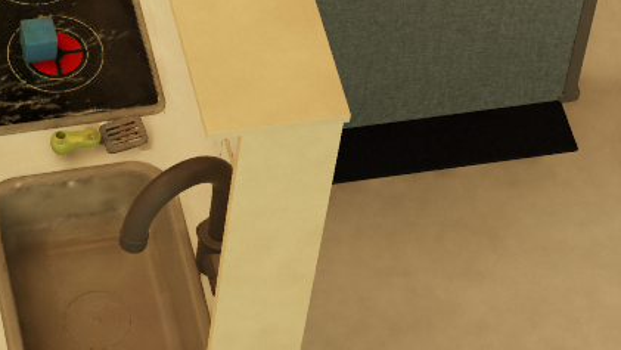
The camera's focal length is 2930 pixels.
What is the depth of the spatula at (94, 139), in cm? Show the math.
Actual size ≈ 9.2 cm
Opposite edges: (51, 148), (145, 130)
Apparent size = √((145 − 51)² + (148 − 130)²) = 96 px
Depth = focal length × actual size ÷ apparent size = 2930 × 9.2 ÷ 96 = 280.8 cm
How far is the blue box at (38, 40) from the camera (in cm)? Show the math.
Actual size ≈ 4.0 cm
Opposite edges: (35, 19), (41, 61)
Apparent size = √((41 − 35)² + (61 − 19)²) = 42 px
Depth = focal length × actual size ÷ apparent size = 2930 × 4.0 ÷ 42 = 279.0 cm
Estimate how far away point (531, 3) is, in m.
3.464
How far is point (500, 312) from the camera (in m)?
3.418
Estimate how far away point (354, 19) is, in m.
3.425
